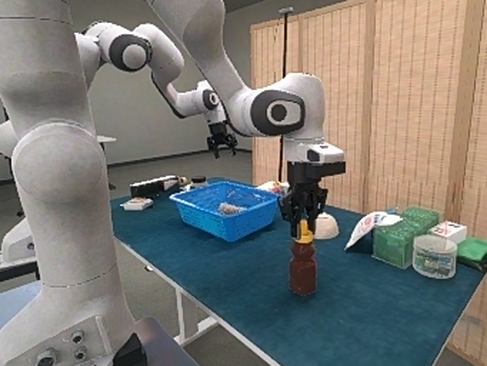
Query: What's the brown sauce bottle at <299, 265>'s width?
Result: approx. 2.5 inches
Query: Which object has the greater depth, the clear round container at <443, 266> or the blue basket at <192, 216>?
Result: the blue basket
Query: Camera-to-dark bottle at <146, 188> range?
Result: approx. 56.2 inches
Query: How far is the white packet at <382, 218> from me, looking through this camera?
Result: approx. 33.9 inches
